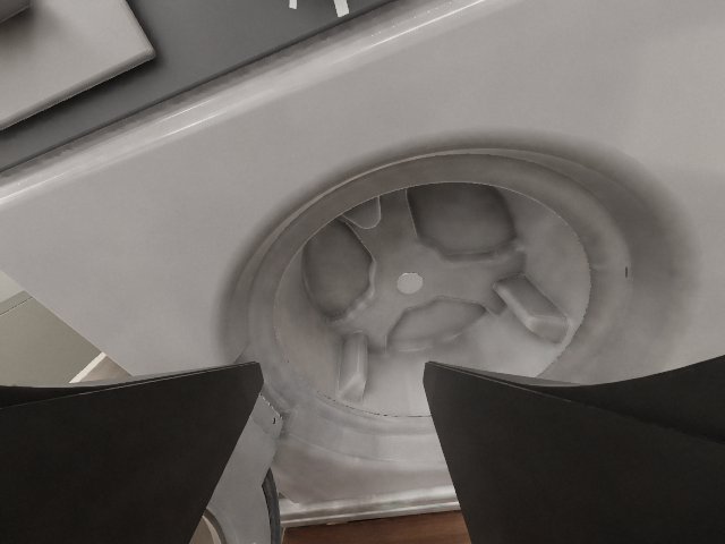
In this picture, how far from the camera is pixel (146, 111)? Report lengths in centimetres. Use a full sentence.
Pixel (146, 111) sits 9.8 cm from the camera.
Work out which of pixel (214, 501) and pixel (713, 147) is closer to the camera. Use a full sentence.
Comparing pixel (214, 501) and pixel (713, 147), the smaller distance from the camera belongs to pixel (713, 147).
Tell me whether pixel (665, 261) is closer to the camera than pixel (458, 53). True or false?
False.
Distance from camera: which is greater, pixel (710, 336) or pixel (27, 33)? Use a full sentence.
Looking at pixel (710, 336) and pixel (27, 33), the one further back is pixel (710, 336).
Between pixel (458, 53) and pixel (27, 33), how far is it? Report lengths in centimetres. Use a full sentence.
In the real scene, pixel (27, 33) and pixel (458, 53) are separated by 13.5 cm, point to point.
